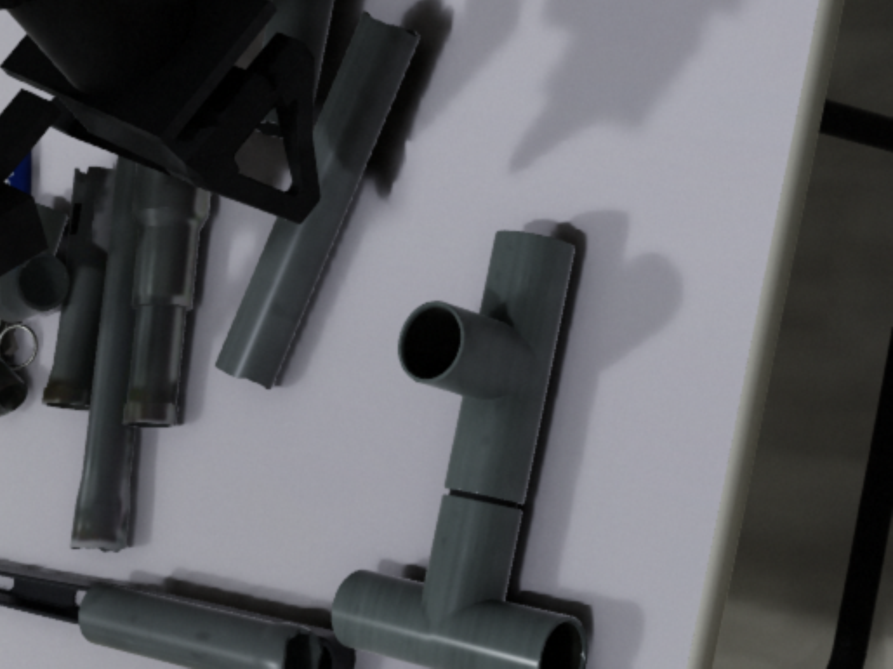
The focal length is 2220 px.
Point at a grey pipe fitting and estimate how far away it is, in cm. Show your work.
Position in the image: (501, 386)
Edge pixels: (448, 488), (499, 231)
Size in the image = √((499 - 448)² + (488 - 231)²) = 262 px
Real size ≈ 10.1 cm
Distance = focal length × real size / size in the image = 2220 × 10.1 / 262 = 85.6 cm
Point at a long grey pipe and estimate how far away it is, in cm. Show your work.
Position in the image: (273, 289)
Edge pixels: (242, 378), (391, 24)
Size in the image = √((391 - 242)² + (378 - 24)²) = 384 px
Real size ≈ 16.2 cm
Distance = focal length × real size / size in the image = 2220 × 16.2 / 384 = 93.7 cm
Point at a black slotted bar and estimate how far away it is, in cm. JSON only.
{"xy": [30, 584], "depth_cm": 103.3}
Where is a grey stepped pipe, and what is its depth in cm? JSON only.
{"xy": [171, 291], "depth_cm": 98.7}
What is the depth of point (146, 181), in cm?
99.5
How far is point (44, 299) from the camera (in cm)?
105.0
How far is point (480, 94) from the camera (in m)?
0.92
